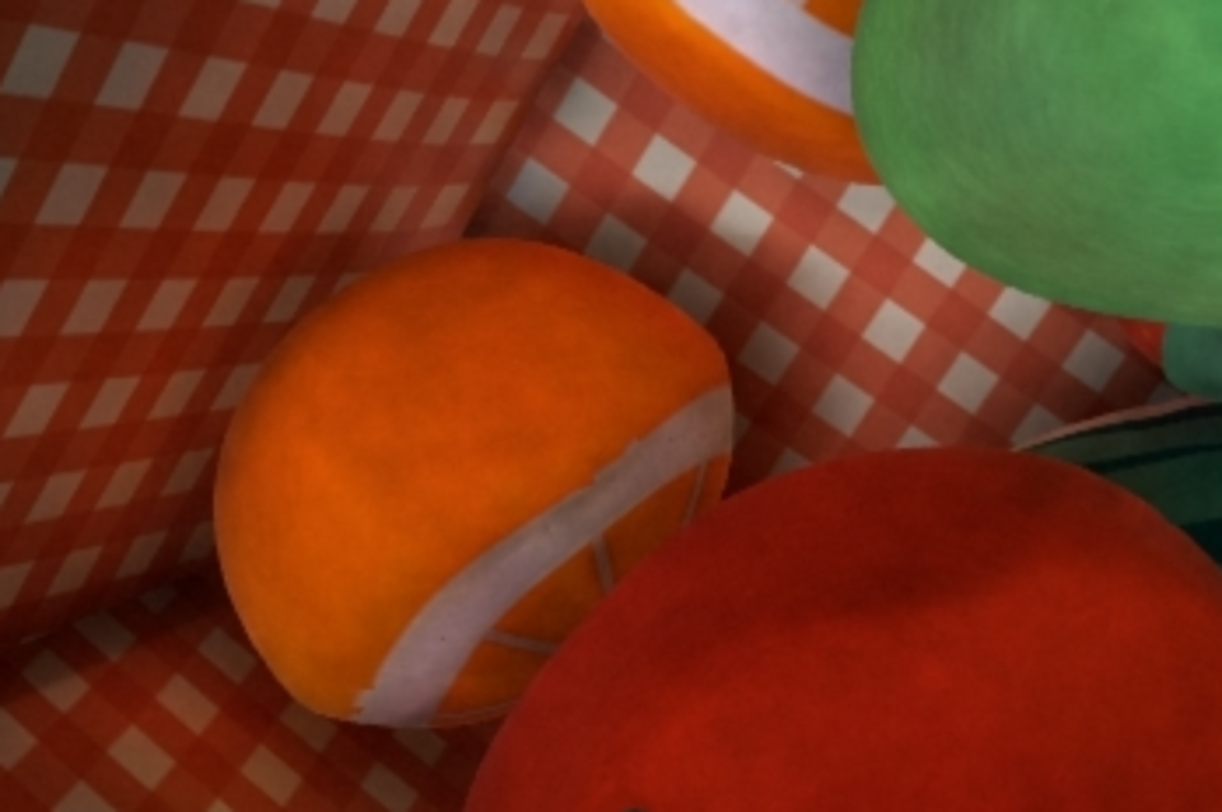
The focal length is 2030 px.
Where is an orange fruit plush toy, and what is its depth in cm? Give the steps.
Location: (551, 372)
Opposite edges: (263, 661), (637, 281)
Span in pixels = sqrt((637 - 263)^2 + (661 - 281)^2) = 533 px
Real span ≈ 5.2 cm
Depth = focal length * real span / span in pixels = 2030 * 5.2 / 533 = 19.8 cm
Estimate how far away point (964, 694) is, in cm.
14.0
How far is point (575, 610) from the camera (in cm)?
20.2
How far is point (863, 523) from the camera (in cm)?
15.6
